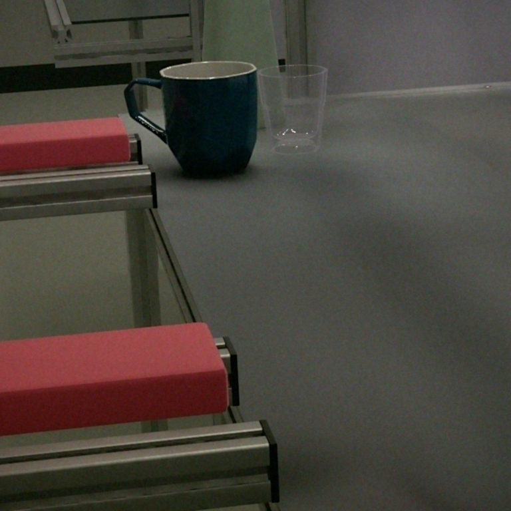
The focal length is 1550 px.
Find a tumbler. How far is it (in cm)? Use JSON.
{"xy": [301, 100], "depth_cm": 137.5}
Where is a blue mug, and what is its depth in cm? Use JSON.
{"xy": [211, 121], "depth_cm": 130.2}
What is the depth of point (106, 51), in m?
2.283
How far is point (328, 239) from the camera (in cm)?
113.5
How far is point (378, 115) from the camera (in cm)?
154.5
